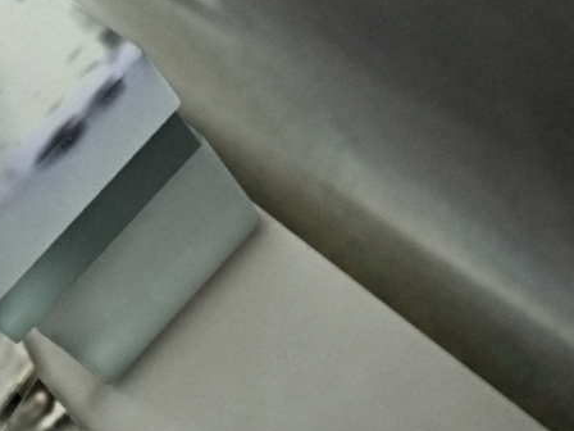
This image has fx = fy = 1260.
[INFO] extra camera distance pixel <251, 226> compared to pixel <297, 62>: 11.9 cm
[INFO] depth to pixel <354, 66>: 40.3 cm
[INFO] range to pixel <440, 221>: 49.0 cm
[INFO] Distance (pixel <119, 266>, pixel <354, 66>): 15.5 cm
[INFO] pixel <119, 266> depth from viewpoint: 51.0 cm
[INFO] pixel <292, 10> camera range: 39.9 cm
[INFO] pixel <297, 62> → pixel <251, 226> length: 13.4 cm
